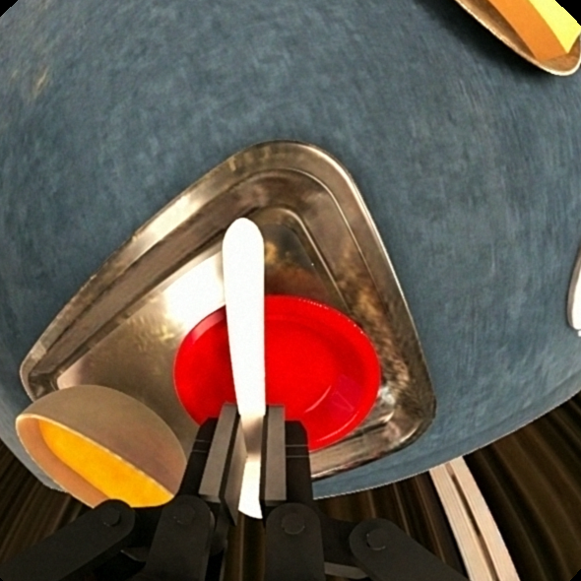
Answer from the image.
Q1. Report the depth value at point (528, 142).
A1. About 3.7 inches from the camera.

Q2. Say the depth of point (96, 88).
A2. Depth: 3.3 inches.

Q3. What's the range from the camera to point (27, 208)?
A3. The camera is 4.0 inches from point (27, 208).

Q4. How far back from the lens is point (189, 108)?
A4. About 3.7 inches from the camera.

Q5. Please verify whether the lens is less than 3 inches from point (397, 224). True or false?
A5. false

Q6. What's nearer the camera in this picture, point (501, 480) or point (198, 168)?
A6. Point (198, 168) is the nearer one.

